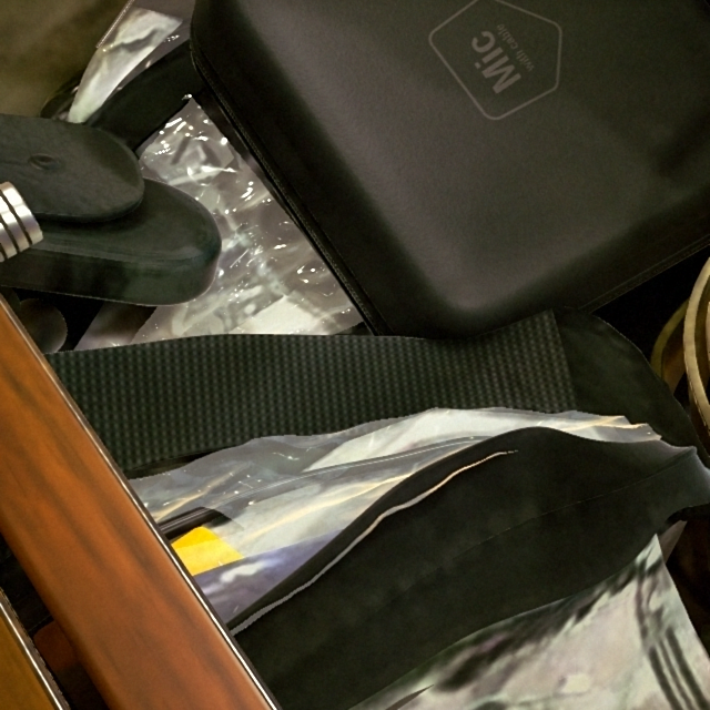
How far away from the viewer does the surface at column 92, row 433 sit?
208 millimeters
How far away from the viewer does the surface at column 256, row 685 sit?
189 millimeters
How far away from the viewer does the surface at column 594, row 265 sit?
404 millimeters
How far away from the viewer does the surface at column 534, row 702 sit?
359 millimeters
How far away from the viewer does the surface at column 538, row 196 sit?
403 millimeters
